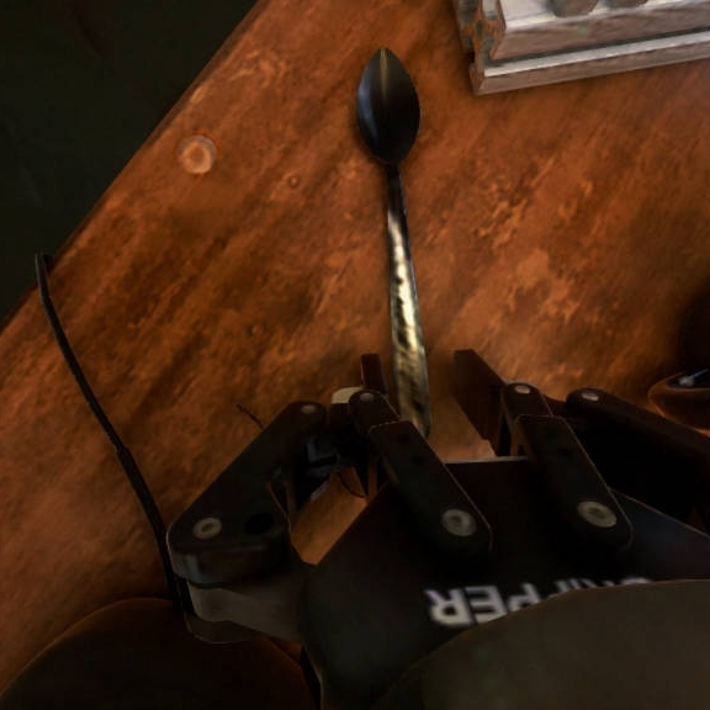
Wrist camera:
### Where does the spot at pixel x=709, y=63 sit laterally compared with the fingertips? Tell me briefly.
Best guess: 16 centimeters to the right.

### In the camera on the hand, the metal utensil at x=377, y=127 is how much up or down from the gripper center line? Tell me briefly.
Around 10 centimeters up, I think.

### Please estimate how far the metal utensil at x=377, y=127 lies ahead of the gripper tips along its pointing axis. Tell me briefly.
6 centimeters.

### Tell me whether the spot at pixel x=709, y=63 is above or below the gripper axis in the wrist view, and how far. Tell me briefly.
13 centimeters up.

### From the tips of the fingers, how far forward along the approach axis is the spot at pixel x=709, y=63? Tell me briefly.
Roughly 8 centimeters ahead of the tips.

